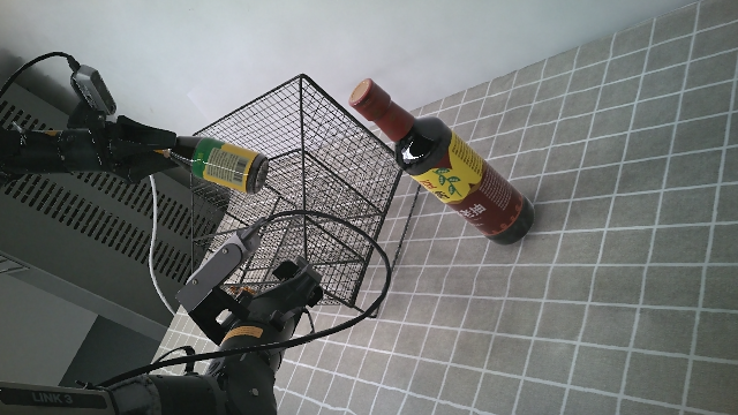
**What distance is pixel (429, 357) from the camera at in mm?**
627

**distance from camera to the dark seasoning bottle at (484, 196) in mm?**
576

**In the actual world, pixel (429, 357) is how far from the dark seasoning bottle at (484, 196) in mm?**
192

**Note to self: check how much farther pixel (170, 370) is from the camera than the black wire rack at (310, 83). Report lengths in mm.**
405

**Quick one: depth of pixel (540, 232) in mm?**
607

**Need depth of pixel (487, 270) from the camera. Report lengths in mm.**
631

**Judging from the image, how far is the black wire rack at (310, 83) from pixel (171, 87) in mm?**
560

